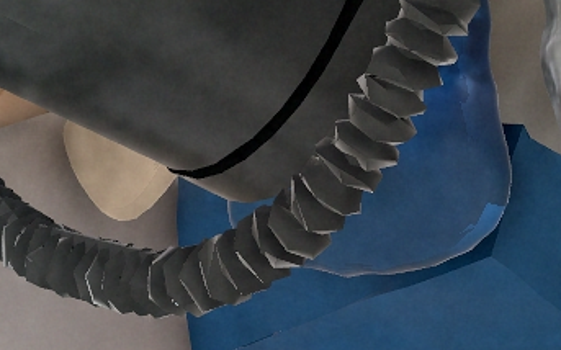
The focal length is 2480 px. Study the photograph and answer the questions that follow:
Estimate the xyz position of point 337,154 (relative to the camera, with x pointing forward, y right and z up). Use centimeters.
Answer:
(32.3, 0.7, 0.3)

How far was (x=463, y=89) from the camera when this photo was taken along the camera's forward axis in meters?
0.74

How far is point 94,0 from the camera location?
358 mm

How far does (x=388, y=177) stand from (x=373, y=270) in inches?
1.25

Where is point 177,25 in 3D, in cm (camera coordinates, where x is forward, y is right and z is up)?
(36.3, -1.5, 2.2)

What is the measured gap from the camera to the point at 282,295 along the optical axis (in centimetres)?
83.6

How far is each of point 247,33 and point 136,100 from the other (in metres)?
0.02

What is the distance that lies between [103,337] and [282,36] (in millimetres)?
492

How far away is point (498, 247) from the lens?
0.75m

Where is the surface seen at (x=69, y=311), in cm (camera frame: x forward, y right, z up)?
(84.6, -7.2, -4.7)

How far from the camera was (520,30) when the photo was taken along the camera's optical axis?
95.5 centimetres

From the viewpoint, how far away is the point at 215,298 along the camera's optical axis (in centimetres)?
33.8

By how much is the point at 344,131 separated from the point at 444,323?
472 mm

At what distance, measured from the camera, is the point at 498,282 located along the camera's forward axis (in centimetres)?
75.7

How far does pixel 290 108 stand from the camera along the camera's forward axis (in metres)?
0.38

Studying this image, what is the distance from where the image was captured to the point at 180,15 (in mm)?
362

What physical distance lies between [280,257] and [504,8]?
2.117ft

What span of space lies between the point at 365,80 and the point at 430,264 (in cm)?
43.4
